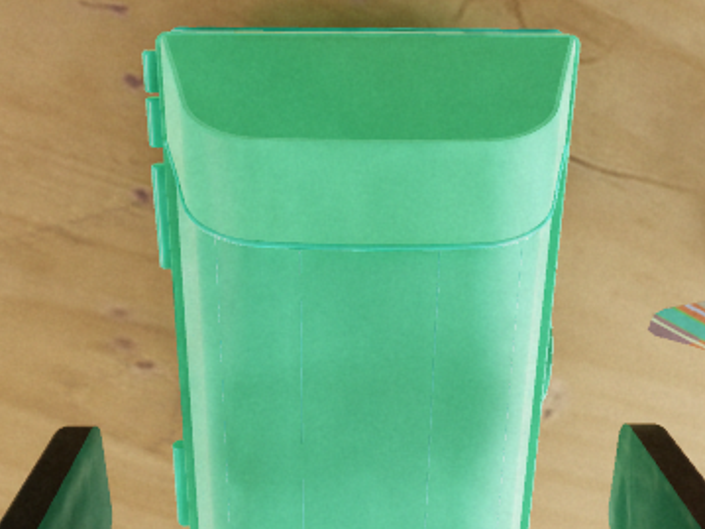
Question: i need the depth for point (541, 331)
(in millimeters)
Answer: approximately 155 mm

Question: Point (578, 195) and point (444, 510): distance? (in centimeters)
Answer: approximately 11.4 cm

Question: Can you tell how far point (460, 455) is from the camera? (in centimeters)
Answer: approximately 13.0 cm

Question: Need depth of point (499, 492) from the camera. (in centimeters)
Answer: approximately 13.7 cm

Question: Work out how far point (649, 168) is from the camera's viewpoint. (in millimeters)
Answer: approximately 213 mm

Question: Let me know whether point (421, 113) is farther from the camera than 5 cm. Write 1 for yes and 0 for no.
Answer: 1

